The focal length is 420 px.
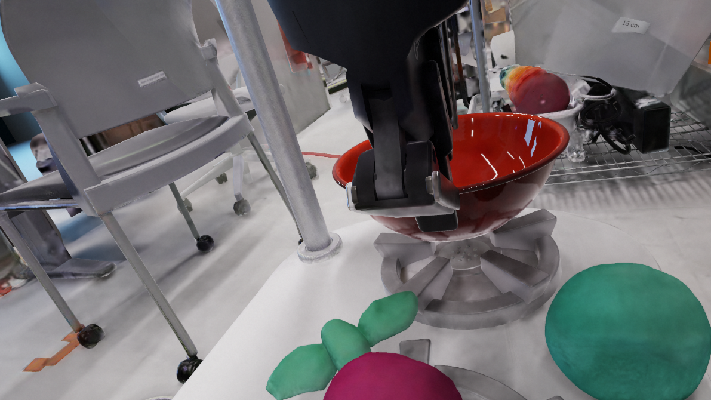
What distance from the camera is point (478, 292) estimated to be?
282 mm

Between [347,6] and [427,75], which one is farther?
[427,75]

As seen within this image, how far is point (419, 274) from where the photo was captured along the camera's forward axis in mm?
287

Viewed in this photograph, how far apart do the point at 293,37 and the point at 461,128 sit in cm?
23.9

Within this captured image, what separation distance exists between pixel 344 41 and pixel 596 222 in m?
0.289

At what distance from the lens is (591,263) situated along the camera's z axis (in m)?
0.290

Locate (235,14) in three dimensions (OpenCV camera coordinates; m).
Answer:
(-0.087, -0.135, 0.306)

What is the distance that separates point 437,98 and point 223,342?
9.88 inches

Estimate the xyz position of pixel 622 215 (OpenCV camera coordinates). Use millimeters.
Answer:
(691, 39, 1073)

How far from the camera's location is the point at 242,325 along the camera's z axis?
330 millimetres

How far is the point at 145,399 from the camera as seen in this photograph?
0.904 m

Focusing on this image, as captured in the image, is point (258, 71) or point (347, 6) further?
point (258, 71)

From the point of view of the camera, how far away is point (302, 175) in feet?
1.190

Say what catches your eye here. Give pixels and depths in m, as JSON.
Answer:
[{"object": "pink beet plushie", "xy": [360, 370], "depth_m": 0.171}, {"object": "green plushie", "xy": [634, 312], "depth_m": 0.178}]

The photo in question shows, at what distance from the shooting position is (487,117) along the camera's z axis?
1.117 ft

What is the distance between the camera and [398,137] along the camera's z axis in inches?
5.59

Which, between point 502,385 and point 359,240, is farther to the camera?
point 359,240

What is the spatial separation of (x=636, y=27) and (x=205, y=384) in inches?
46.81
